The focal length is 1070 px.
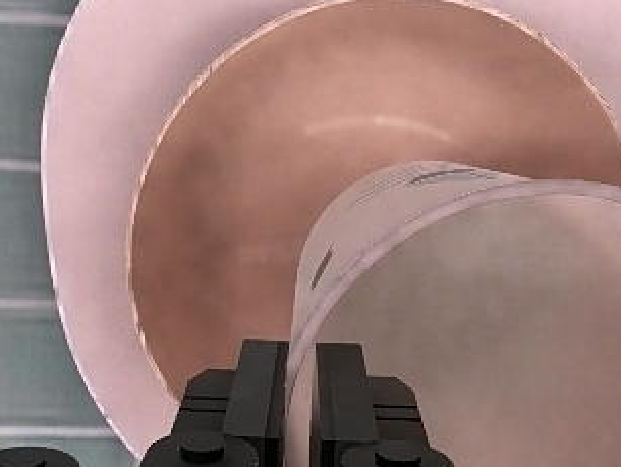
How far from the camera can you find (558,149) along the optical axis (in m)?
0.264

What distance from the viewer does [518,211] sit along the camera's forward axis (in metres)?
0.202

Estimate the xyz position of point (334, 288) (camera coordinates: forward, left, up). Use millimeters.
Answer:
(140, -3, -7)

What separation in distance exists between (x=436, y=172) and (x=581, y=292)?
0.131 ft

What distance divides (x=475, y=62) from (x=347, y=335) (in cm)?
8.4

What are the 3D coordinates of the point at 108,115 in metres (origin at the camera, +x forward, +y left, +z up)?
(0.264, 0.050, 0.029)

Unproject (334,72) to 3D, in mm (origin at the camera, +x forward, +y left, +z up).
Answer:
(270, -6, 40)

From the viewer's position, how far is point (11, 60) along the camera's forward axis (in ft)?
0.918

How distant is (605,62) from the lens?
0.958 feet

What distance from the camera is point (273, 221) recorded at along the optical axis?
28.6cm

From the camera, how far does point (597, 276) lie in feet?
0.637

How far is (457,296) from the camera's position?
22.0cm

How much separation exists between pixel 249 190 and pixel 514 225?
0.301 ft

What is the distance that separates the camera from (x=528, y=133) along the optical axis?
0.270 meters

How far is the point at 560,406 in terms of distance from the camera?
0.661 feet
